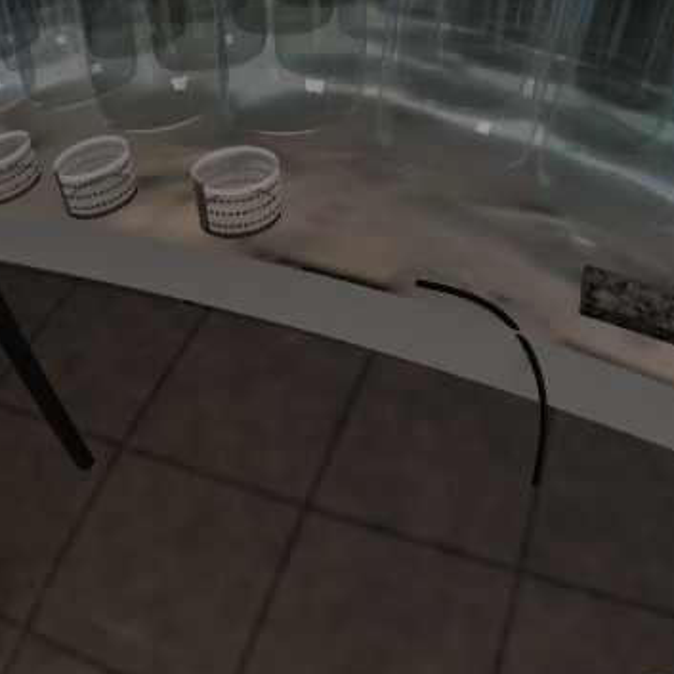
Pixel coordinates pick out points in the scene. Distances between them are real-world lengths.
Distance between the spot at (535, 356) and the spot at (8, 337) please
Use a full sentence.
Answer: The spot at (8, 337) lies at a distance from the spot at (535, 356) of about 85.9 cm.
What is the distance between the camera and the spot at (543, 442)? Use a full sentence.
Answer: The range from the camera to the spot at (543, 442) is 19.4 cm.
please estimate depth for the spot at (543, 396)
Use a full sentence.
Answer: The spot at (543, 396) has a depth from the camera of 19.2 cm.
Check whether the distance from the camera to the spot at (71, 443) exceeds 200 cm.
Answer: nope
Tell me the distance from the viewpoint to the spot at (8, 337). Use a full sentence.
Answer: The distance from the camera to the spot at (8, 337) is 84.0 cm.
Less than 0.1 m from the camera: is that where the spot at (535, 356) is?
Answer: nope
